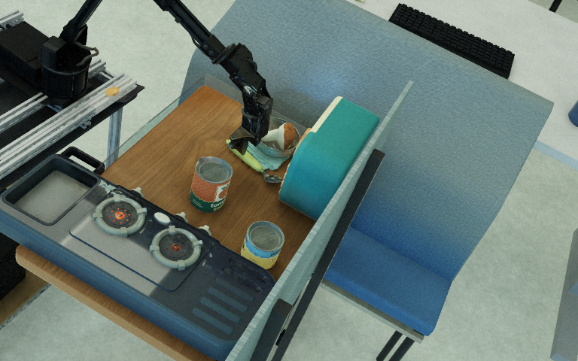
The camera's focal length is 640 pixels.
Prompt: Looking at the picture, what's the actual width of the tomato can at pixel [205, 186]? Use a full sentence.
Response: In reality, the tomato can at pixel [205, 186] is 6.5 centimetres wide.

Prompt: I need the length of the tomato can at pixel [205, 186]. Use a full sentence.
Response: End to end, the tomato can at pixel [205, 186] spans about 10.3 centimetres.

Prompt: Report the point-to-point distance between the dark blue toy stove at pixel [58, 213] and the spoon at pixel [254, 162]. Use a full sentence.
Response: Taking depth into account, the dark blue toy stove at pixel [58, 213] and the spoon at pixel [254, 162] are 38.9 centimetres apart.

